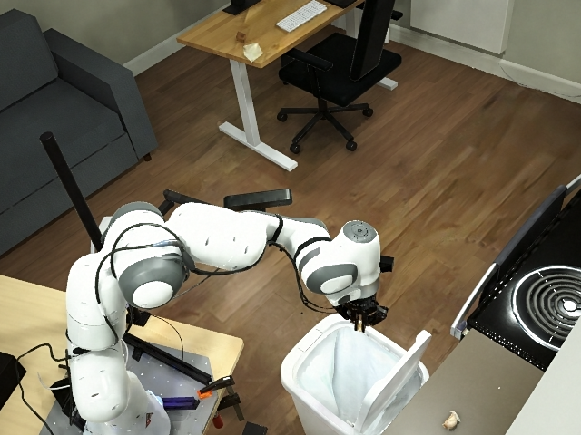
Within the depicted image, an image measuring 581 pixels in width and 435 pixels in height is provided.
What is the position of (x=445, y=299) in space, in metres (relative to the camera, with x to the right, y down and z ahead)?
(0.660, 0.351, 2.553)

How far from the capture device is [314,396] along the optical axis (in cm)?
192.9

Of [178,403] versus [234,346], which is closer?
[178,403]

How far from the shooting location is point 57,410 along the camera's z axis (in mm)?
1571

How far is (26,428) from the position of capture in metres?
1.557

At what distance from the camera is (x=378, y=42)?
9.023 feet

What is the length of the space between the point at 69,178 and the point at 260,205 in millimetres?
459

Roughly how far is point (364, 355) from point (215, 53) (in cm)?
164.9

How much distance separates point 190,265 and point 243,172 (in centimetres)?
228.0

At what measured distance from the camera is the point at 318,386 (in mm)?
1922

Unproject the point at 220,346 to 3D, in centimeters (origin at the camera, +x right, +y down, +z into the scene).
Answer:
(-19.9, 36.6, 166.8)

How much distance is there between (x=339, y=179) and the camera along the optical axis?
314.0cm

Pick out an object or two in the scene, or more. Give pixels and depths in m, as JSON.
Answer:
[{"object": "oven handle", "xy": [455, 329], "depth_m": 1.498}, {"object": "office chair", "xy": [340, 71], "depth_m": 2.972}, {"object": "keyboard", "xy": [289, 24], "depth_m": 2.862}]

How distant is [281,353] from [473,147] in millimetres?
1563

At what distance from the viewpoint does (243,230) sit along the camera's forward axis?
42.37 inches

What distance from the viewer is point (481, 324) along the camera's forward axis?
1.409 m

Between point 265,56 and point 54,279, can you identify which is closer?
point 265,56
